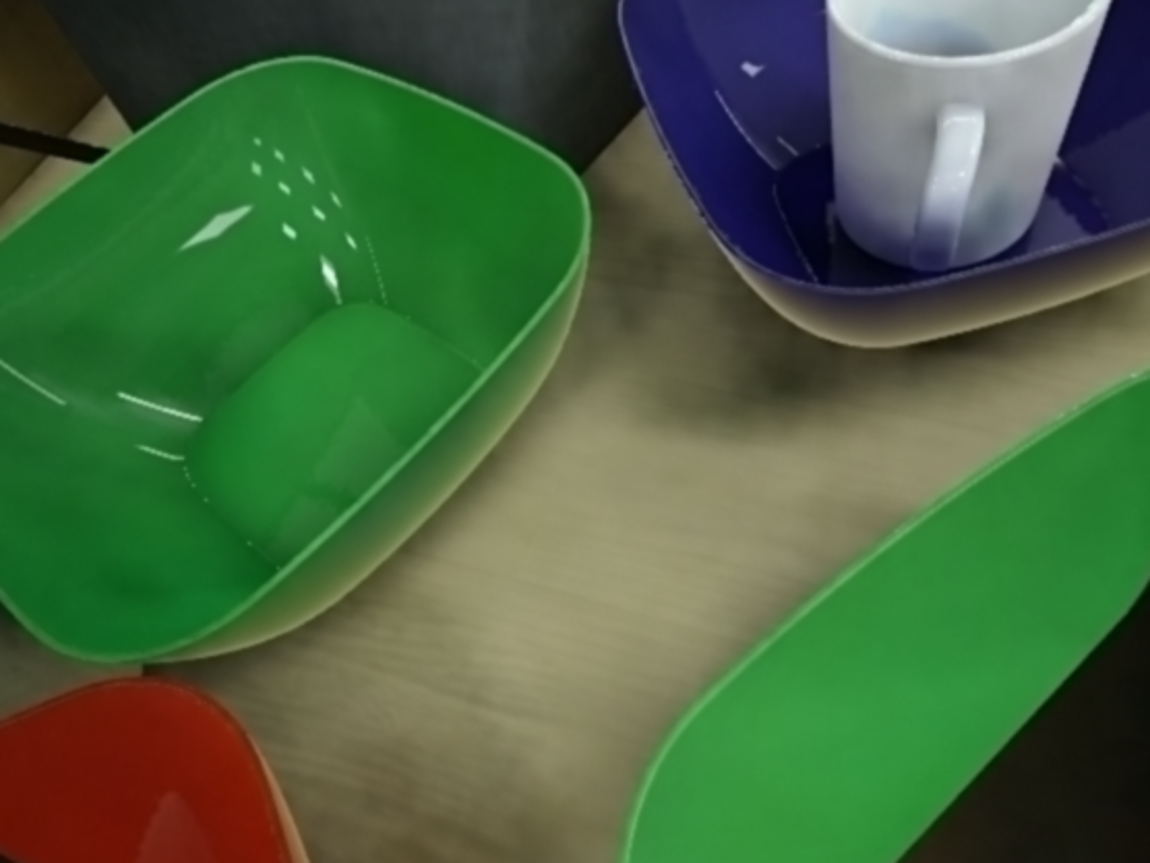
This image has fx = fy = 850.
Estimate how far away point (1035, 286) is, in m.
0.22
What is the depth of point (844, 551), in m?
0.26
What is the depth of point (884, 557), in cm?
17.6
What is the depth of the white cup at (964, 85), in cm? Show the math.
True size ≈ 7.7 cm
Edges: (827, 37), (1067, 122)
Apparent size = sqrt((1067 - 827)^2 + (122 - 37)^2) = 255 px
Depth = focal length * true size / apparent size = 850 * 7.7 / 255 = 25.7 cm
